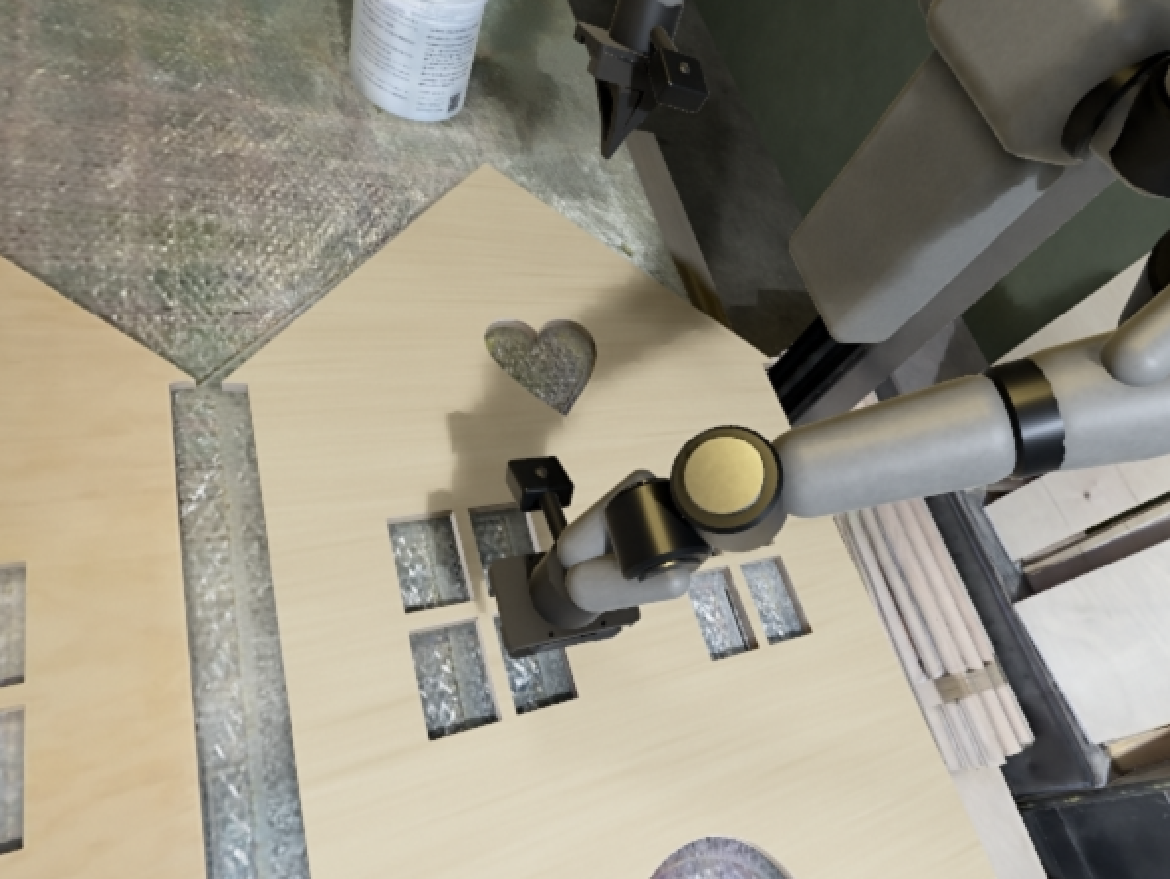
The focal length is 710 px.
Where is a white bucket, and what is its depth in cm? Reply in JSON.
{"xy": [403, 76], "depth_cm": 88.8}
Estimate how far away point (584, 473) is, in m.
0.77
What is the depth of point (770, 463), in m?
0.39
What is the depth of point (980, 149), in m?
0.66
